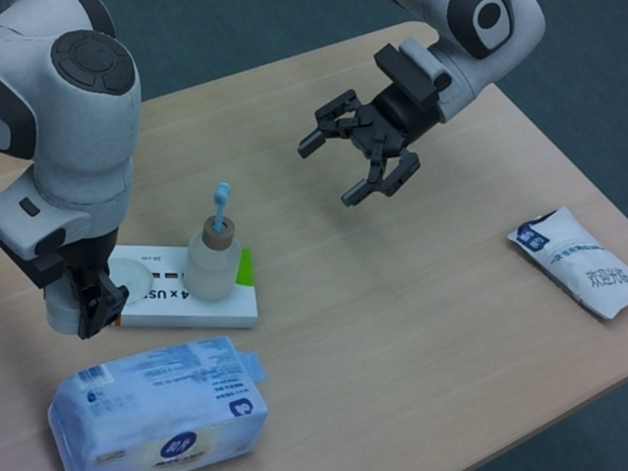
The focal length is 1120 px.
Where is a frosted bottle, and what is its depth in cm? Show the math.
Pixel: (221, 268)
Edges: (185, 262), (236, 272)
Size in the image = √((236 − 185)² + (272 − 262)²) = 52 px
True size ≈ 6.4 cm
Depth = focal length × true size / size in the image = 1120 × 6.4 / 52 = 137.8 cm
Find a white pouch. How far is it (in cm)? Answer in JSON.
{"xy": [572, 243], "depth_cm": 153.7}
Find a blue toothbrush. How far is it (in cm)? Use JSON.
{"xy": [218, 194], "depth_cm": 125.0}
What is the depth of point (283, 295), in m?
1.44
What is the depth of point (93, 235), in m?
1.01
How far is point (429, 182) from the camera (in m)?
1.62
